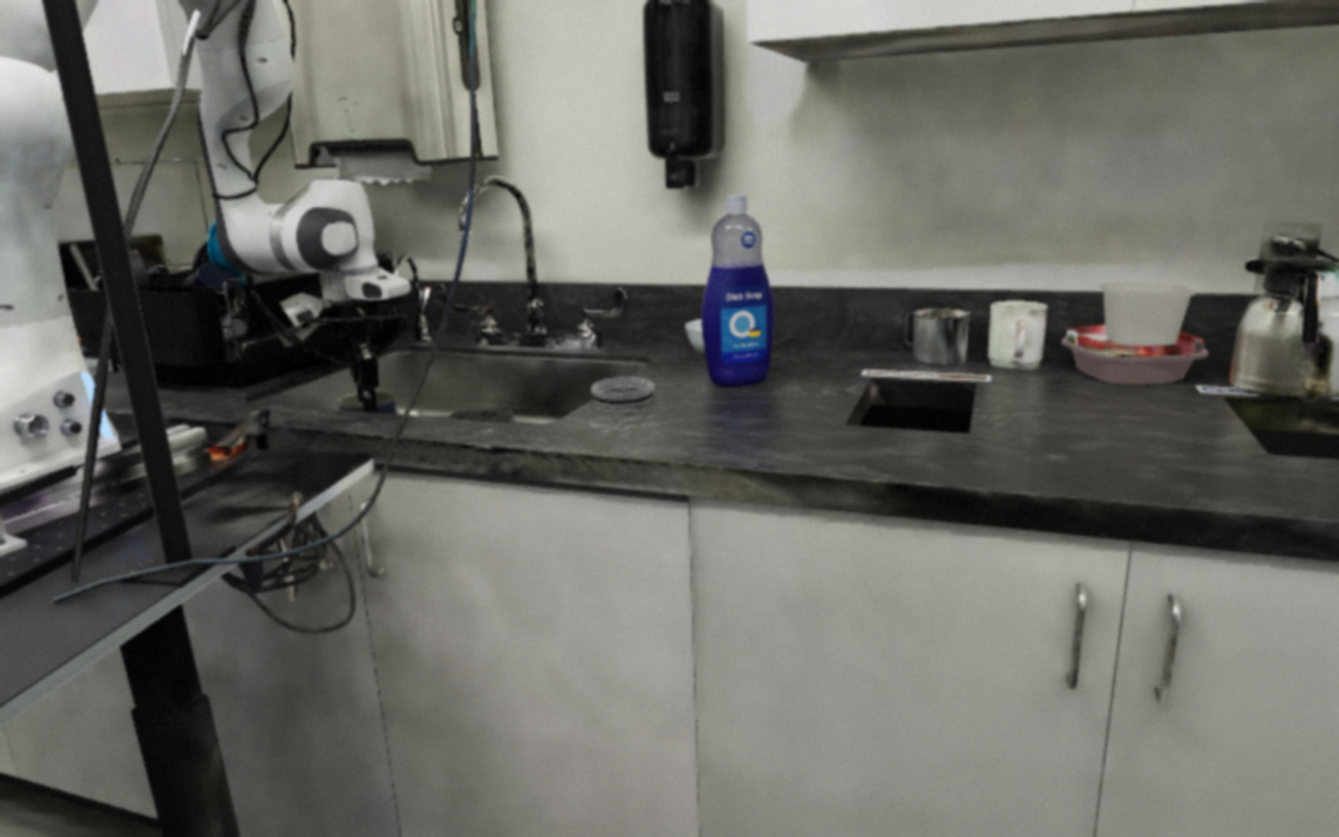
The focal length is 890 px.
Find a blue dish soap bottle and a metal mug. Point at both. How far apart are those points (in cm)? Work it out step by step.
Blue dish soap bottle: pixel (734, 311), depth ≈ 125.2 cm
Metal mug: pixel (938, 323), depth ≈ 133.7 cm
Difference in the image plane ≈ 31.4 cm
Depth difference = 133.7 − 125.2 = 8.5 cm
Distance = √(difference in the image plane² + depth difference²) = √(31.4² + 8.5²) = 32.5 cm
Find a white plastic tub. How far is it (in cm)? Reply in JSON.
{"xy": [1128, 325], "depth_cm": 120.9}
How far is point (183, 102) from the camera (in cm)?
180.0
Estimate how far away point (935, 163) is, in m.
1.38
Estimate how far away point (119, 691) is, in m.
1.49
